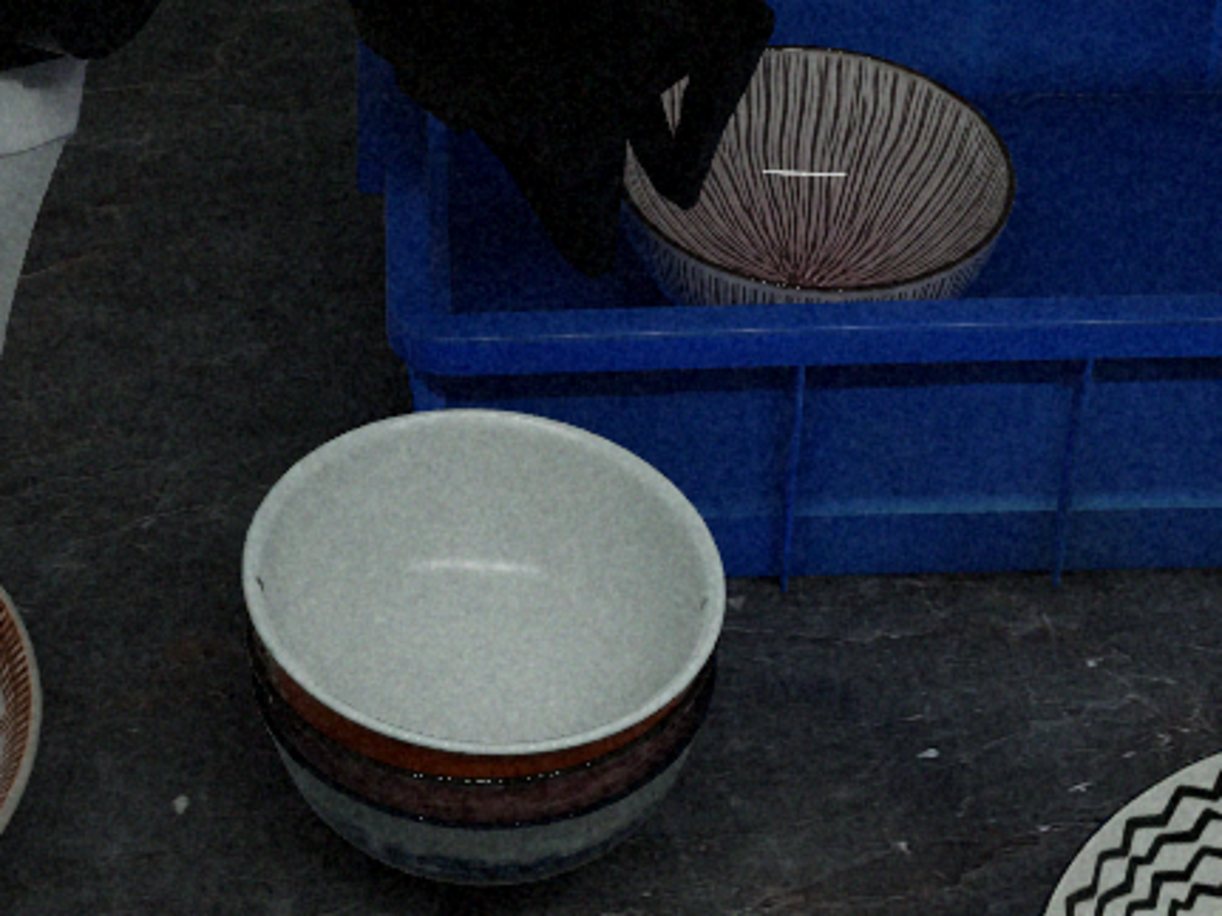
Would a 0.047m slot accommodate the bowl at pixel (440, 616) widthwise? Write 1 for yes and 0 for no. 0
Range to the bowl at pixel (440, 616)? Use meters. roughly 1.001m
